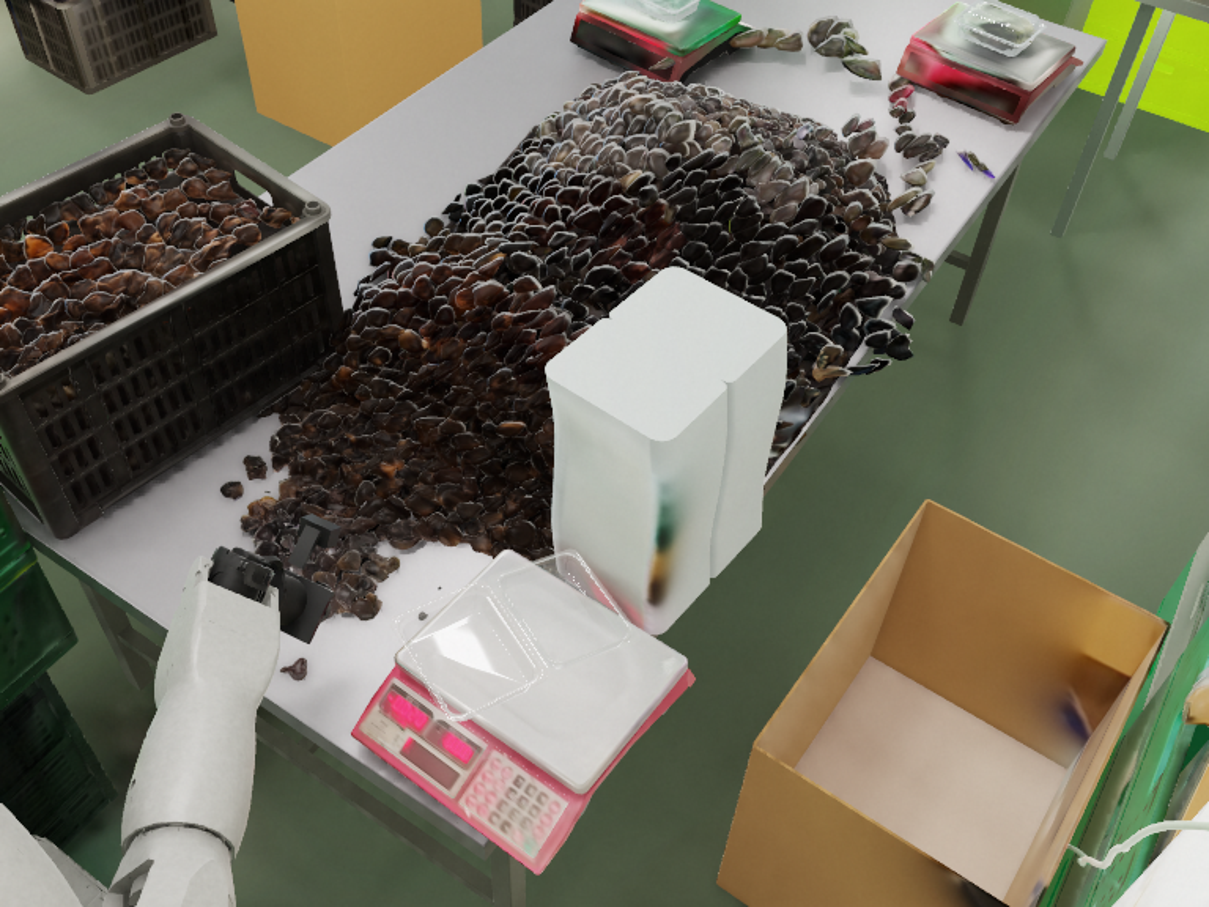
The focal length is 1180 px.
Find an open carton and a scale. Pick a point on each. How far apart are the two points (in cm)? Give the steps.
Open carton: at (998, 682), depth ≈ 237.3 cm
Scale: at (1022, 84), depth ≈ 245.2 cm
Gap across the image ≈ 122.7 cm
Depth gap = 245.2 - 237.3 = 7.9 cm
Total distance = sqrt(gap across the image^2 + depth gap^2) = sqrt(122.7^2 + 7.9^2) = 123.0 cm
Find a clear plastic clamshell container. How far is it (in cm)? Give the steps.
Position in the image: (460, 670)
Opposite edges: (417, 673), (604, 588)
Apparent span = sqrt((604 - 417)^2 + (673 - 588)^2) = 205 px
Real span ≈ 26.6 cm
Depth = focal length * real span / apparent span = 1180 * 26.6 / 205 = 153.1 cm
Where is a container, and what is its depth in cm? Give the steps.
Position in the image: (990, 30)
Opposite edges: (961, 12), (1032, 39)
Apparent span = sqrt((1032 - 961)^2 + (39 - 12)^2) = 76 px
Real span ≈ 15.9 cm
Depth = focal length * real span / apparent span = 1180 * 15.9 / 76 = 246.9 cm
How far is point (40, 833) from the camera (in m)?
2.144
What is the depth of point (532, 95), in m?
2.534
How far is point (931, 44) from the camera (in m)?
2.538
